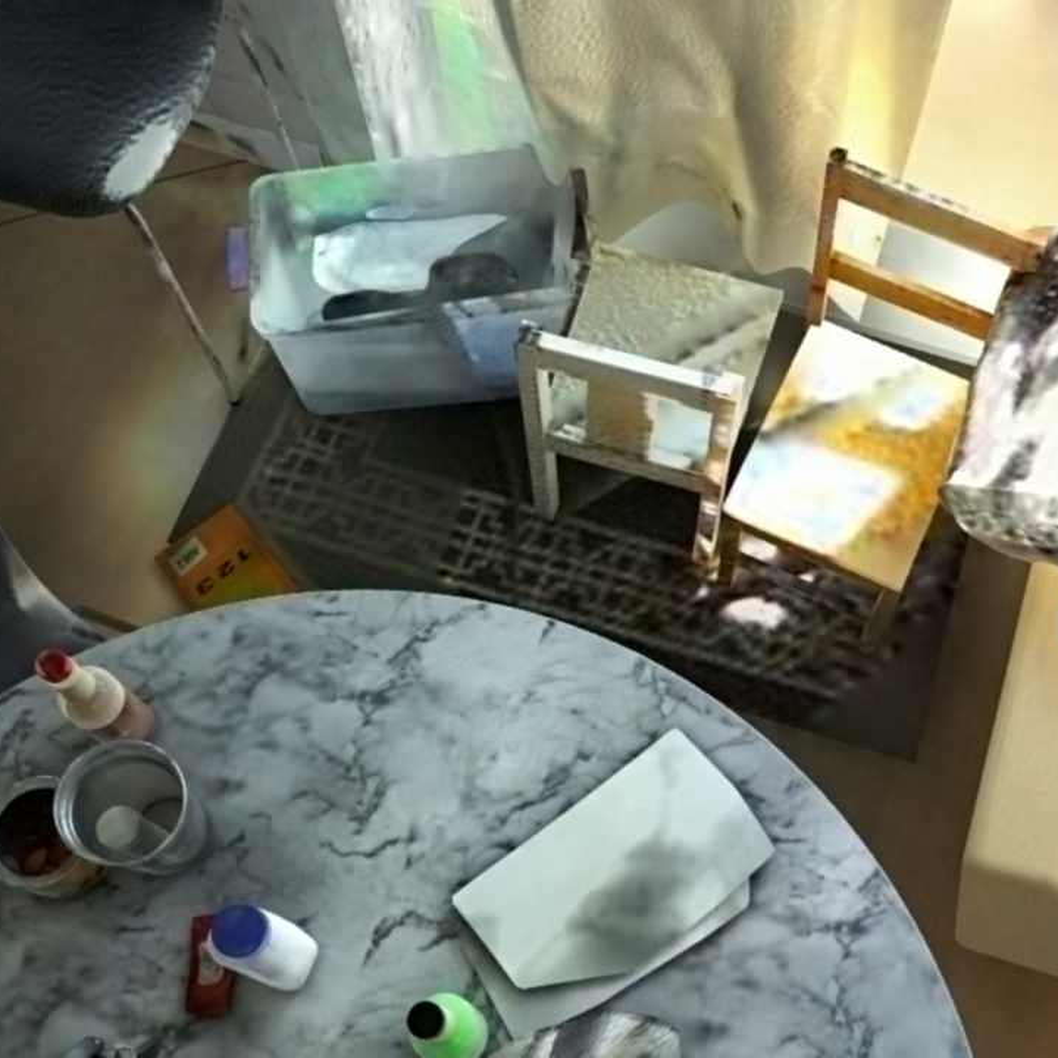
If you measured from the camera, would the white flat sheet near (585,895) or the chair near (65,85) be closer? Answer in a sentence.

The nearer one is the white flat sheet.

how wide would u say the white flat sheet is
Answer in a sentence.

I'd put it at 0.14 m.

Longest side of the white flat sheet — how long? Tell me briefly.

About 0.26 m.

